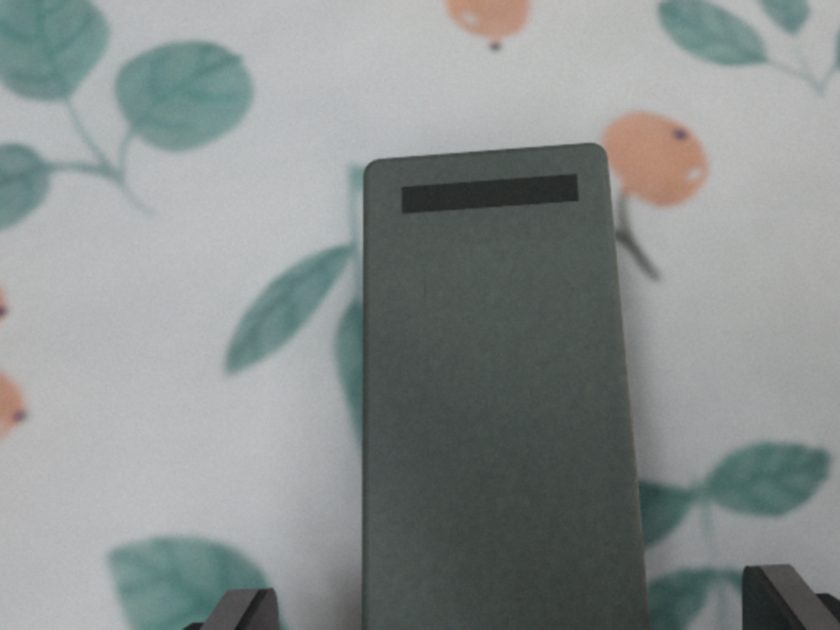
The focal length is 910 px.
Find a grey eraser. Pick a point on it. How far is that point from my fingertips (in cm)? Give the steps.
Where the fingertips would meet: pixel (512, 625), depth ≈ 15.0 cm
Grey eraser: pixel (502, 471), depth ≈ 15.0 cm
Ahead = object depth − fingertip depth = 15.0 − 15.0 = 0.0 cm
Right of the fingertips ≈ -0.2 cm
Down from the fingertips ≈ -2.5 cm
Straight-line distance = √(ahead² + right² + down²) = √(0.0² + (-0.2)² + (-2.5)²) = 2.5 cm
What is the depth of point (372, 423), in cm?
15.4
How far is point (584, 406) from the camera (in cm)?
15.2
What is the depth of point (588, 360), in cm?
15.5
